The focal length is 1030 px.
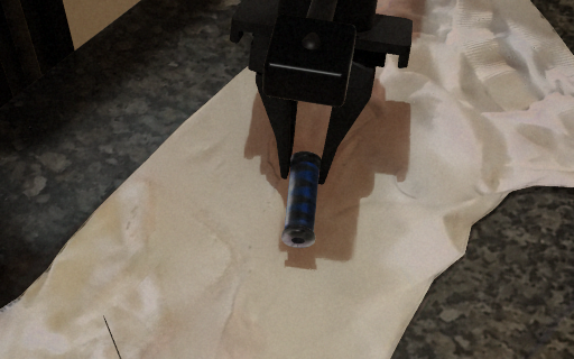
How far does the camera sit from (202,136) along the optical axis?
27.56 inches

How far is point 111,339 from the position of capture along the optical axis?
0.621 metres

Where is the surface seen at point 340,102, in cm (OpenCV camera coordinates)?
(2.6, -3.8, 51.3)

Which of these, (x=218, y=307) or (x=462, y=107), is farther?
(x=462, y=107)

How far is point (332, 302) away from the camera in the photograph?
637 mm

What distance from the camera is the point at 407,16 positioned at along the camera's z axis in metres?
0.747

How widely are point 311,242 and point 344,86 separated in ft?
0.465

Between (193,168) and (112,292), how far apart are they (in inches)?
4.01

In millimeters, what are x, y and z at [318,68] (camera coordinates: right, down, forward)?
(16, -54, 502)

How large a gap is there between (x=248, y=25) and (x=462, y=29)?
22.3cm

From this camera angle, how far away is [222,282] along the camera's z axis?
641 mm

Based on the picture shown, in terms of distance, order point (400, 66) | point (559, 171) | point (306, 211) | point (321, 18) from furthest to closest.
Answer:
point (559, 171)
point (306, 211)
point (400, 66)
point (321, 18)

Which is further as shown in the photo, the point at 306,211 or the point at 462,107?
the point at 462,107

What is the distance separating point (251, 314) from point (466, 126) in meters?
0.200

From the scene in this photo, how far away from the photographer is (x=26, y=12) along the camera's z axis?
83.2 centimetres

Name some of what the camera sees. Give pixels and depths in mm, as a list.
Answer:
- blue black cylinder (292, 236): 614 mm

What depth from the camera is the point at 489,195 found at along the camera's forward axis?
67.7 centimetres

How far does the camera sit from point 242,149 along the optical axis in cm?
69.4
